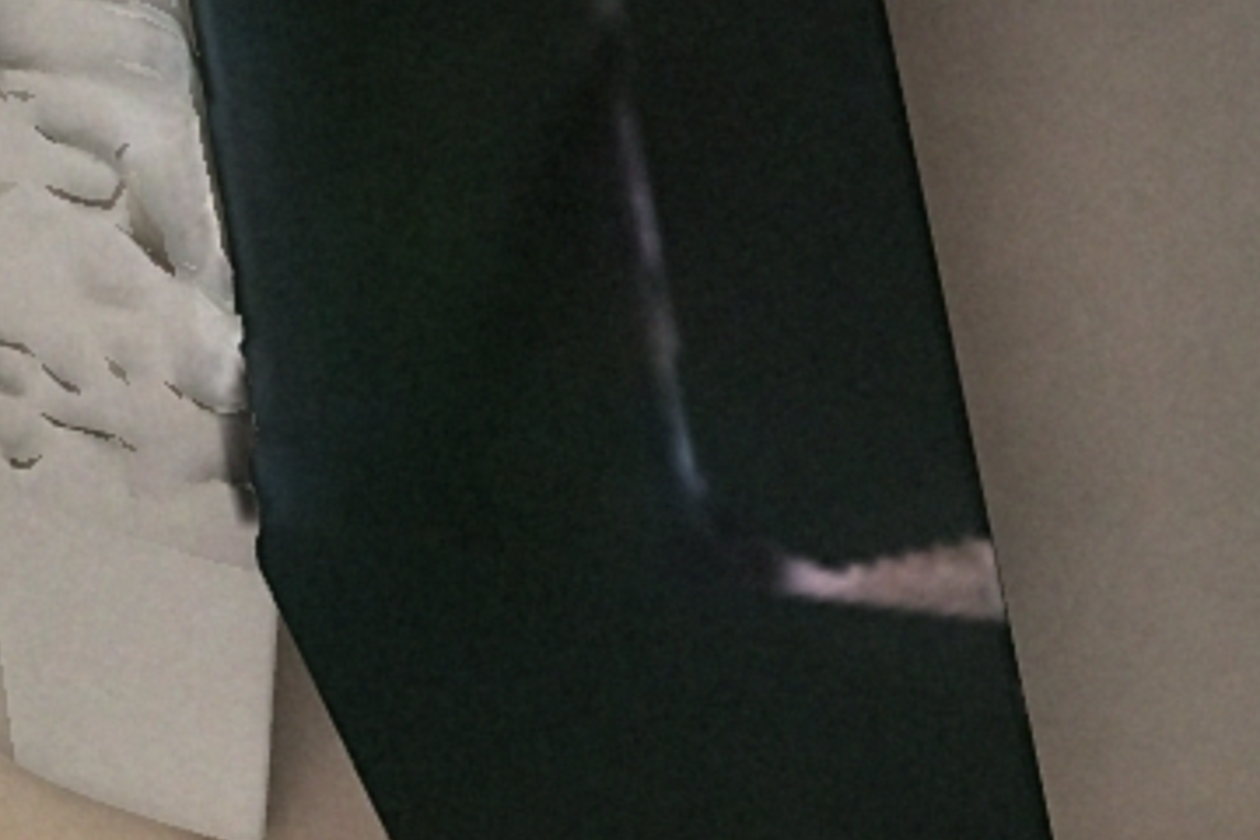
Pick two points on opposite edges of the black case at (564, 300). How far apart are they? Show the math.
Actual size: about 21.8 cm
Endpoints: (248, 365), (930, 227)
Size in pixels = sqrt((930 - 248)^2 + (365 - 227)^2) = 696 px
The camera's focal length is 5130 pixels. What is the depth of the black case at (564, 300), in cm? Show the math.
Distance from the camera = focal length * actual size / size in pixels = 5130 * 21.8 / 696 = 160.7 cm
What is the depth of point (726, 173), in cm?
161.1
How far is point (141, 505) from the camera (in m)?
1.607
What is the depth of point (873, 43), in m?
1.613
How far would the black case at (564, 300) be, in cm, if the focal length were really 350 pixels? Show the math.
Distance from the camera = focal length * actual size / size in pixels = 350 * 21.8 / 696 = 11.0 cm
